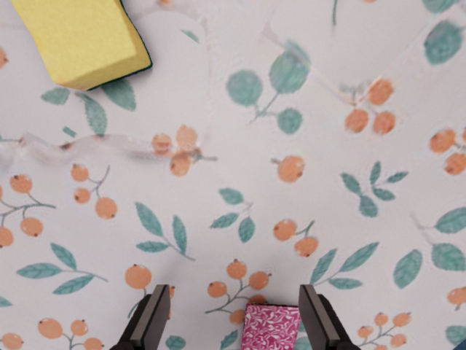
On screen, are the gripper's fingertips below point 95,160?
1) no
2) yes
2

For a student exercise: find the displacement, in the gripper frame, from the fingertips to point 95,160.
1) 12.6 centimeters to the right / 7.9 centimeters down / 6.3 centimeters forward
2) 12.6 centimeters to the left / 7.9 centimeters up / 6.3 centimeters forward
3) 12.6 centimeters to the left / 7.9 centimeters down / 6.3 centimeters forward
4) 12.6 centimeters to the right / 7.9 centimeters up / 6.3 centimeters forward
2

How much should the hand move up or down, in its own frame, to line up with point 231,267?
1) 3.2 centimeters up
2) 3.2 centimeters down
2

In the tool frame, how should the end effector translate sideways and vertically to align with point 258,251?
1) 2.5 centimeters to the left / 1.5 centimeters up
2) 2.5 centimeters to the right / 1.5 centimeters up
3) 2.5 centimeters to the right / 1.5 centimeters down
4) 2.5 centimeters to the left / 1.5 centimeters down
3

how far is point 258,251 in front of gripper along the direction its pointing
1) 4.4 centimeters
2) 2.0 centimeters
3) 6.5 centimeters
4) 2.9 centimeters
3

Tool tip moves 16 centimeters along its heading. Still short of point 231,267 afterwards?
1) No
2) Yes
1

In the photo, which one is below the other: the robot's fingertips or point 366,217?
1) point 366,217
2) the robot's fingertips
2

